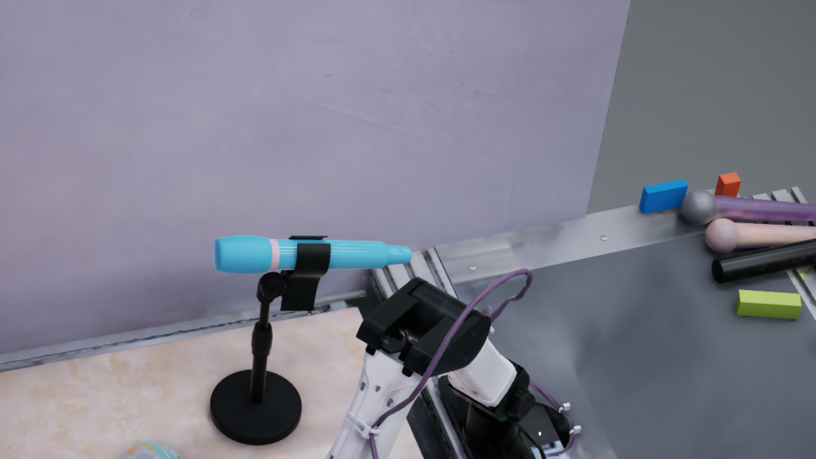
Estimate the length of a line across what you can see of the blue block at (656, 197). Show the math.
Real span ≈ 6.3 cm
Opposite edges: (639, 201), (685, 192)
Span in the image = √((685 - 639)² + (201 - 192)²) = 47 px
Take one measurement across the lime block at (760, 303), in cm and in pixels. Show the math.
Real span ≈ 8.4 cm
Opposite edges: (735, 302), (801, 306)
Span in the image = √((801 - 735)² + (306 - 302)²) = 66 px
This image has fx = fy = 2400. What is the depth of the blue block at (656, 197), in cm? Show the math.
Depth = focal length × real span / span in the image = 2400 × 6.3 / 47 = 321.7 cm
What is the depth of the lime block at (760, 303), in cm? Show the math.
Depth = focal length × real span / span in the image = 2400 × 8.4 / 66 = 305.5 cm
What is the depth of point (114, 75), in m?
2.74
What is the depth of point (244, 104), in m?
2.84
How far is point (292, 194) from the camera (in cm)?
297.7
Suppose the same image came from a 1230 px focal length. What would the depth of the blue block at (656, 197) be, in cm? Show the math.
Depth = focal length × real span / span in the image = 1230 × 6.3 / 47 = 164.9 cm
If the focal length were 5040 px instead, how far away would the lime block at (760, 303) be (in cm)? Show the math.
Depth = focal length × real span / span in the image = 5040 × 8.4 / 66 = 641.5 cm
